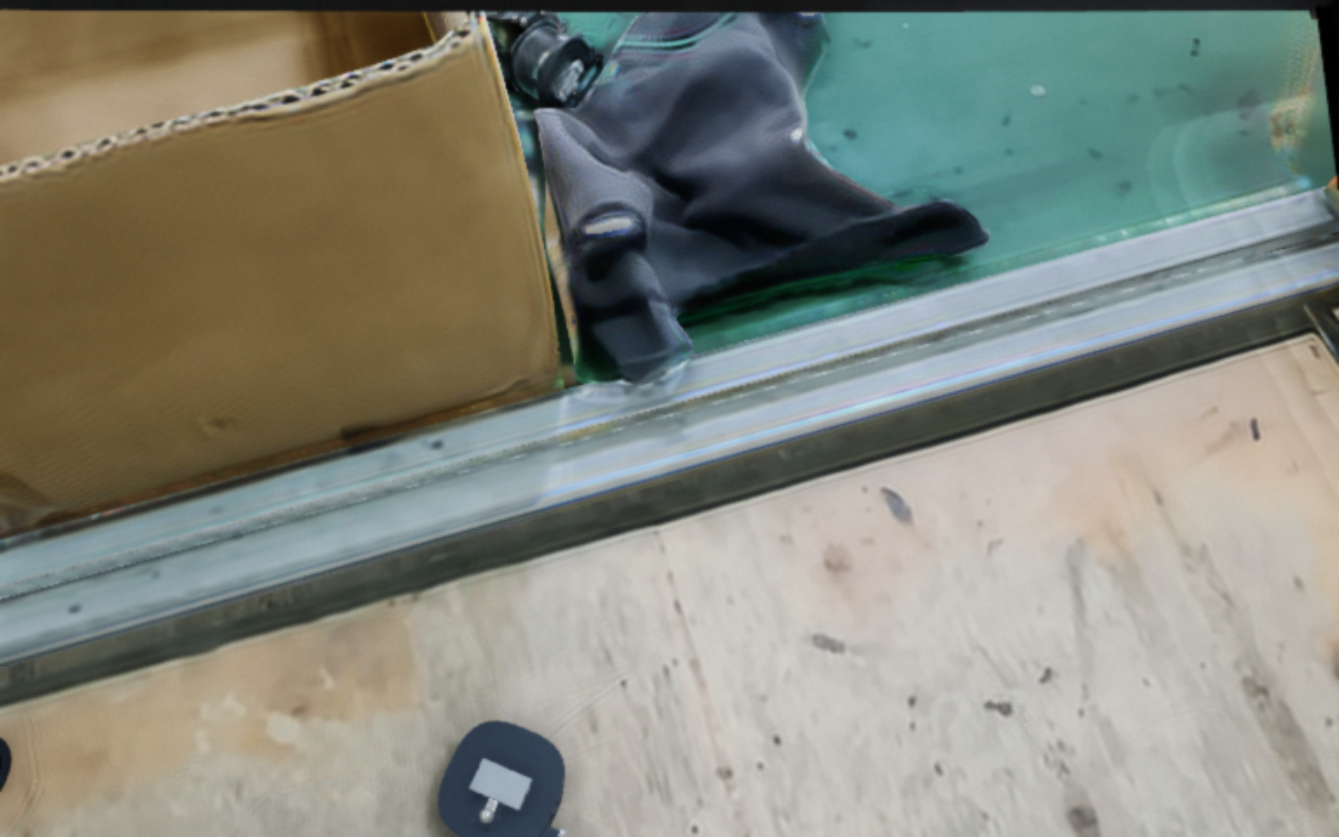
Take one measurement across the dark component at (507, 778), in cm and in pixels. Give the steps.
Real size ≈ 3.6 cm
Edges: (442, 778), (564, 778)
Apparent size = 564 − 442 = 122 px
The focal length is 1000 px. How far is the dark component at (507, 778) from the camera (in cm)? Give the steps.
Distance from the camera = focal length × real size / apparent size = 1000 × 3.6 / 122 = 29.5 cm
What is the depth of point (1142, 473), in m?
0.37
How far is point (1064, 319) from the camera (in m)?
0.38
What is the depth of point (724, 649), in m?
0.34
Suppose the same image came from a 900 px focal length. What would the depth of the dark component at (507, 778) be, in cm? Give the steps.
Distance from the camera = focal length × real size / apparent size = 900 × 3.6 / 122 = 26.6 cm
